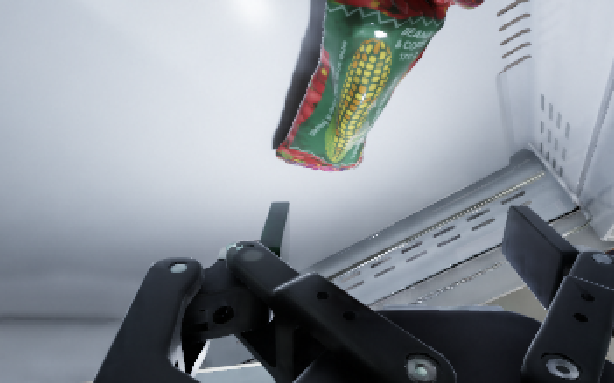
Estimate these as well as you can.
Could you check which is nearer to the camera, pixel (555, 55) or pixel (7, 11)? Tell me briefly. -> Pixel (7, 11) sits closer.
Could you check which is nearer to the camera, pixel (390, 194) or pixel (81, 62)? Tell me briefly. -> Pixel (81, 62) sits closer.
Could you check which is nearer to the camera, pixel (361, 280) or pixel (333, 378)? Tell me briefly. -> Pixel (333, 378) sits closer.
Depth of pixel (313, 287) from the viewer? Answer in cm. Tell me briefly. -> 9.6 cm, roughly.
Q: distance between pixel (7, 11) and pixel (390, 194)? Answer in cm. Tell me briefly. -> They're about 35.1 cm apart.
